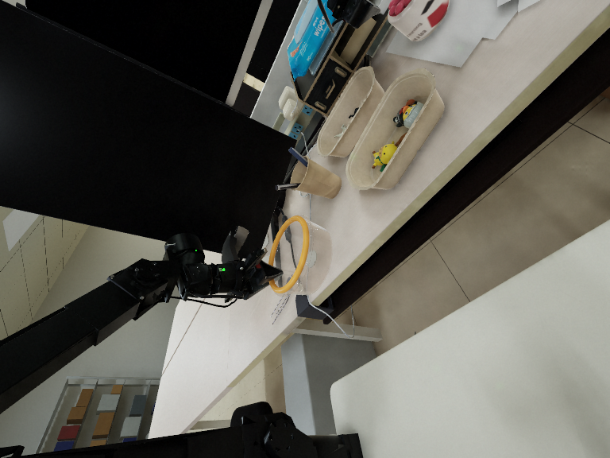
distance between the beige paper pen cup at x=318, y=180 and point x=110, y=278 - 38.1 centimetres
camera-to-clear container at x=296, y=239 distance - 59.3 centimetres
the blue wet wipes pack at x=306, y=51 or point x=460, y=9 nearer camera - point x=460, y=9
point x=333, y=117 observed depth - 60.7 centimetres
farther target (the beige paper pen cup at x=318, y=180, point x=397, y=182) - the beige paper pen cup at x=318, y=180
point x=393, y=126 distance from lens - 46.0 centimetres
